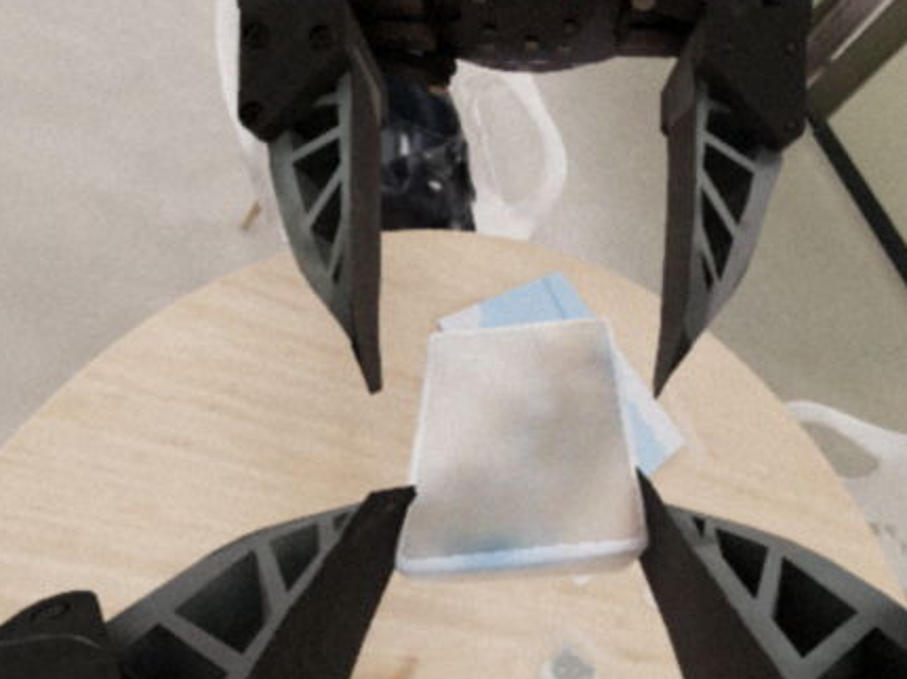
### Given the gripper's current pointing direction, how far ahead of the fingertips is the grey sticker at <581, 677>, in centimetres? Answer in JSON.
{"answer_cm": 24.1}

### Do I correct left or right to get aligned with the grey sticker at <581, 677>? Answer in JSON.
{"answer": "right"}

